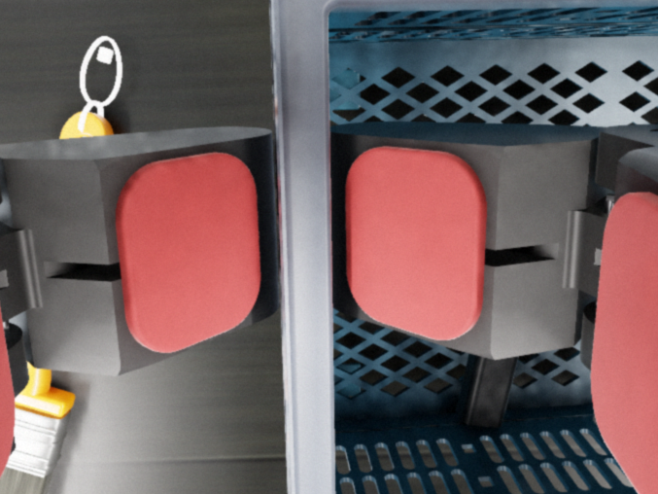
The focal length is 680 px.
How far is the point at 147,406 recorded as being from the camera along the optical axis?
342mm

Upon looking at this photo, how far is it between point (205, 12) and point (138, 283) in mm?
237

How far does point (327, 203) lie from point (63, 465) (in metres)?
0.286

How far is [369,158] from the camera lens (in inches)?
4.94

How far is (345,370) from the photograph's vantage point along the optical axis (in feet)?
1.004

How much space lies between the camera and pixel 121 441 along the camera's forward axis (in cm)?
34.4

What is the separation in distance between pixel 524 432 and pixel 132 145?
238 mm

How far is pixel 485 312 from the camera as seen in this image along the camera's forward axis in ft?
0.390

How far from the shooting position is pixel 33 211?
0.111m

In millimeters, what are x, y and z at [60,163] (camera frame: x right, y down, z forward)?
(-43, -13, 107)

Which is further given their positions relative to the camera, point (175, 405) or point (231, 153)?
point (175, 405)

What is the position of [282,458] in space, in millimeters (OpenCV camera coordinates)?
(-24, 108, 345)

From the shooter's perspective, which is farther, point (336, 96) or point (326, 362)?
point (336, 96)

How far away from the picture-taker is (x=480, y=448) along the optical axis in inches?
11.40

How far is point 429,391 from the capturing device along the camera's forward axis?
0.311 meters

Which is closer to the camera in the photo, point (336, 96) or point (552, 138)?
point (552, 138)
